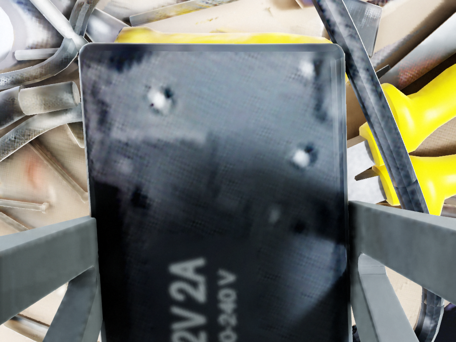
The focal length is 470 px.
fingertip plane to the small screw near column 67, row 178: 0.086 m.
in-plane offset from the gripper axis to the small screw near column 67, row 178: Left by 0.068 m, down by 0.023 m.
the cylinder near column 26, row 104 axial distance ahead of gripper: 0.071 m.
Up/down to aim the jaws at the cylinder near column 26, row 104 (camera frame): Up.
